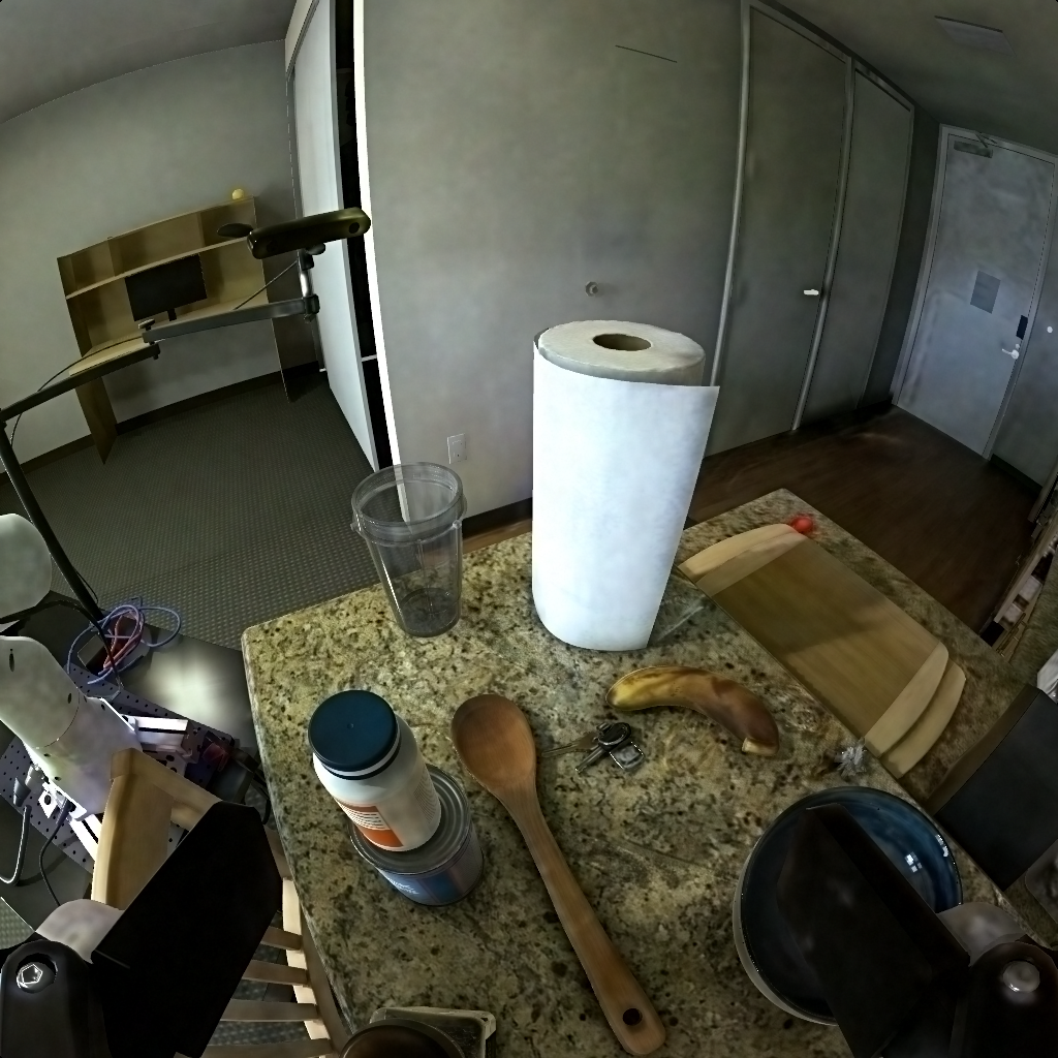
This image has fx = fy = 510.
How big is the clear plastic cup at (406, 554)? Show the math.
Physical size ≈ 17.2 cm
Opposite edges: (404, 632), (410, 462)
Apparent size = √((410 − 404)² + (632 − 462)²) = 170 px
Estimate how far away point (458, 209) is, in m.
1.40
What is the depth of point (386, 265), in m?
1.40
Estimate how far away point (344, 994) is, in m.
0.24
